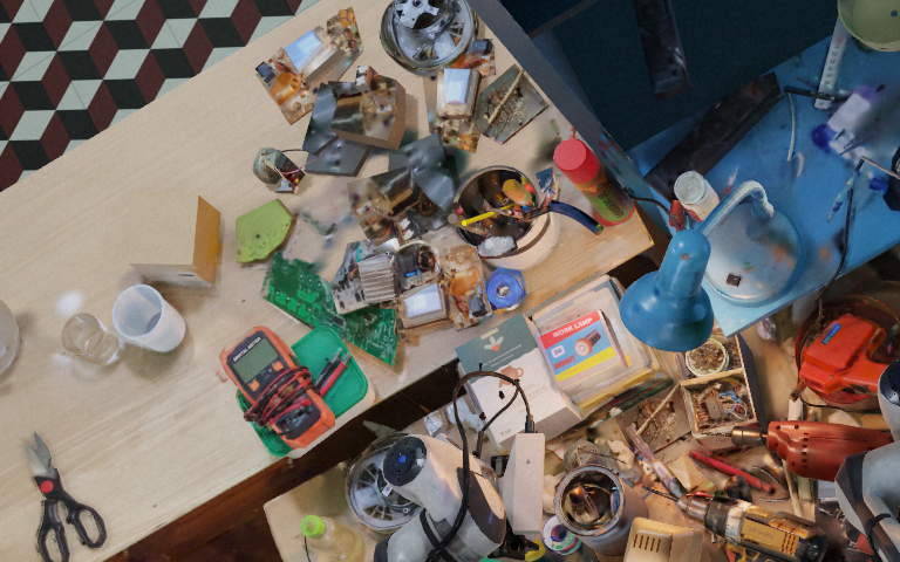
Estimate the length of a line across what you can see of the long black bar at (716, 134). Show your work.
Physical span: about 22.2 cm
Opposite edges: (657, 191), (777, 78)
Span in pixels = sqrt((777 - 657)^2 + (191 - 78)^2) = 165 px
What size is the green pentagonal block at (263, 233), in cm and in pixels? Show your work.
Physical span: about 9.7 cm
Opposite edges: (235, 248), (295, 218)
Span in pixels = sqrt((295 - 235)^2 + (248 - 218)^2) = 67 px
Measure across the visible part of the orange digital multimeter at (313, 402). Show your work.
Physical span: about 9.6 cm
Opposite edges: (284, 374), (334, 422)
Span in pixels = sqrt((334 - 284)^2 + (422 - 374)^2) = 69 px
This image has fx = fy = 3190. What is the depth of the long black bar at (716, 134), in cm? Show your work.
Depth = focal length * physical span / span in pixels = 3190 * 22.2 / 165 = 429.2 cm
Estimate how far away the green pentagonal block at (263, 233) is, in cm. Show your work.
Depth = focal length * physical span / span in pixels = 3190 * 9.7 / 67 = 461.8 cm
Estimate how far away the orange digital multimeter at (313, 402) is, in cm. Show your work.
Depth = focal length * physical span / span in pixels = 3190 * 9.6 / 69 = 443.8 cm
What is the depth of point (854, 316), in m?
4.315
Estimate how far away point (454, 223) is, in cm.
428.1
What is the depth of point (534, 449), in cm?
417.2
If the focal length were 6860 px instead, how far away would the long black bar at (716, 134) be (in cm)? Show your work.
Depth = focal length * physical span / span in pixels = 6860 * 22.2 / 165 = 923.0 cm
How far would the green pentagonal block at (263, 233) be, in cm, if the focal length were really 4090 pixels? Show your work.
Depth = focal length * physical span / span in pixels = 4090 * 9.7 / 67 = 592.1 cm
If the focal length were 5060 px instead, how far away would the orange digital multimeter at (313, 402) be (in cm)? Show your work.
Depth = focal length * physical span / span in pixels = 5060 * 9.6 / 69 = 704.0 cm
